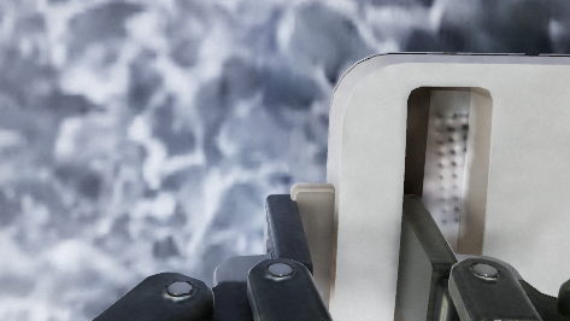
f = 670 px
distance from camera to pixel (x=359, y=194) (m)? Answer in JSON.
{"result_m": 0.152}
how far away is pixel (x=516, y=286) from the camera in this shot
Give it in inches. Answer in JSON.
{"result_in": 4.7}
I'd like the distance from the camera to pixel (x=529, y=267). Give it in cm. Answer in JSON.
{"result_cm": 15.9}
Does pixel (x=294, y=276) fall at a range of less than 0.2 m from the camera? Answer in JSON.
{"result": true}
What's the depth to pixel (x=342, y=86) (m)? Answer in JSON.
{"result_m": 0.161}
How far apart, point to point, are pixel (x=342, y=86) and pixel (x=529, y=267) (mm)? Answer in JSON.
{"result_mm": 60}
